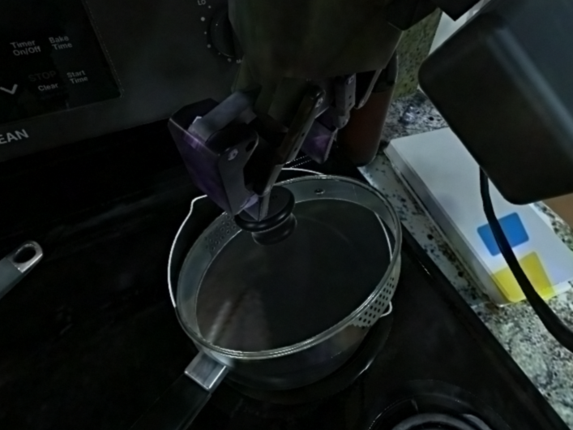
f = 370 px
the glass lid at 280,298 distance to camera: 274 millimetres.
point 30,406 depth estimate: 387 millimetres.
more remote of point 442,286 and point 26,110: Point 442,286.
depth at point 162,10: 319 millimetres.
camera range to point 83,369: 403 millimetres.
point 391,283 depth estimate: 281 millimetres.
point 60,410 depth (from camera): 384 millimetres.
